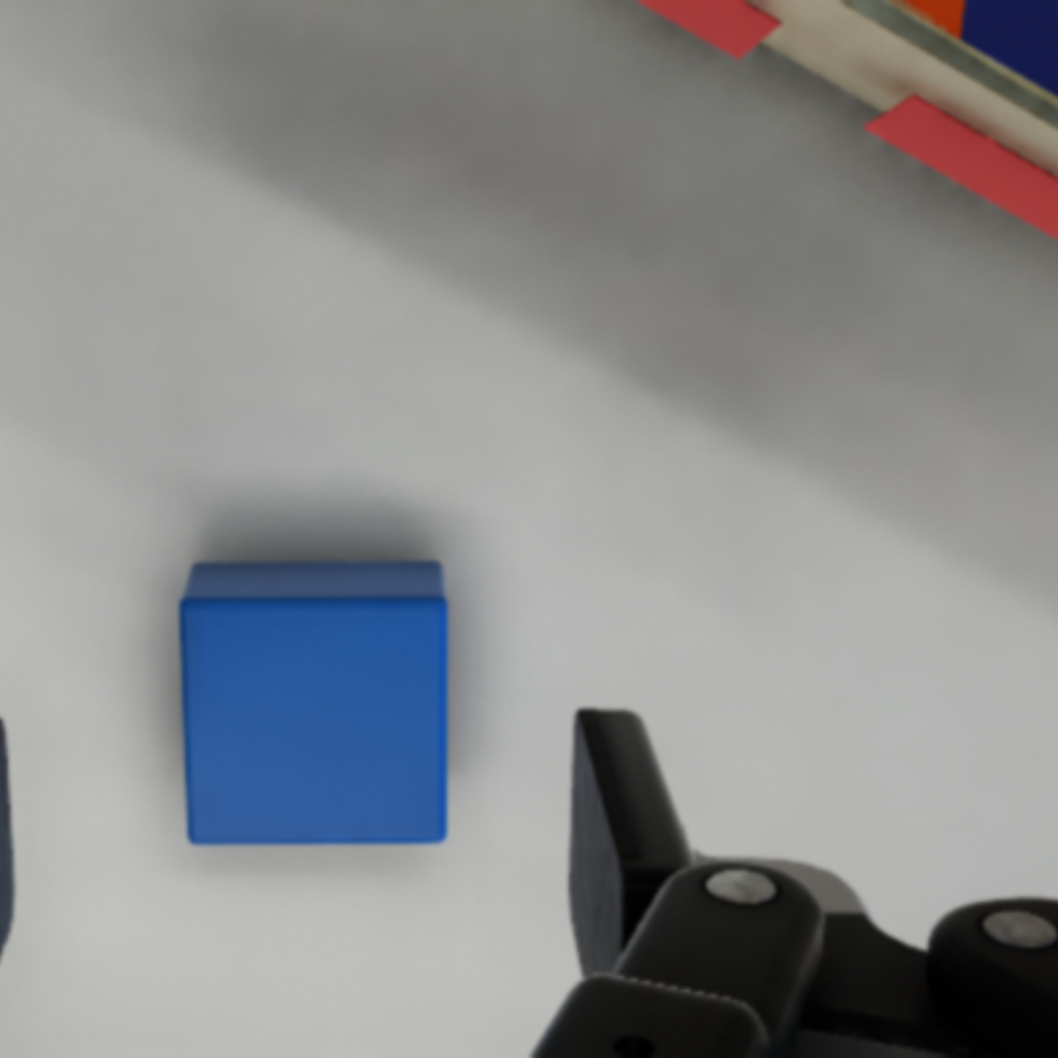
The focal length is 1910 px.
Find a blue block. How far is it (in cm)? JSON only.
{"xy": [355, 654], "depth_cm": 20.7}
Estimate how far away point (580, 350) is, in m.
0.213
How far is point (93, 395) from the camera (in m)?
0.215
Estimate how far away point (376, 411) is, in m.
0.215
